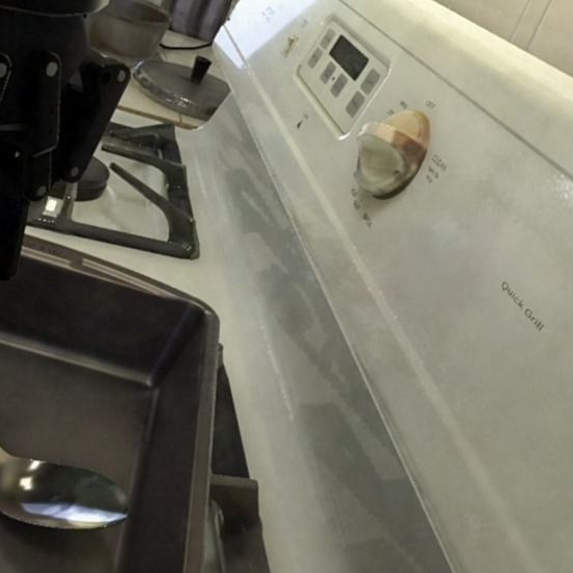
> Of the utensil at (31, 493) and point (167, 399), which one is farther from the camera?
Between the utensil at (31, 493) and point (167, 399), the one that lies farther from the camera is point (167, 399).
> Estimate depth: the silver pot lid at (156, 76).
The silver pot lid at (156, 76) sits 92.0 cm from the camera.
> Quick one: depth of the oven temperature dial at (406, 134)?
From the viewpoint of this photo, the oven temperature dial at (406, 134) is 38.1 cm away.
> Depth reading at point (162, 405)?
The camera depth at point (162, 405) is 40.8 cm.
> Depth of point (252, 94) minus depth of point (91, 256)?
Point (252, 94) is more remote from the camera than point (91, 256) by 21.5 cm.
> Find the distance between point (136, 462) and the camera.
Along the camera's viewing axis, point (136, 462) is 38.2 cm out.
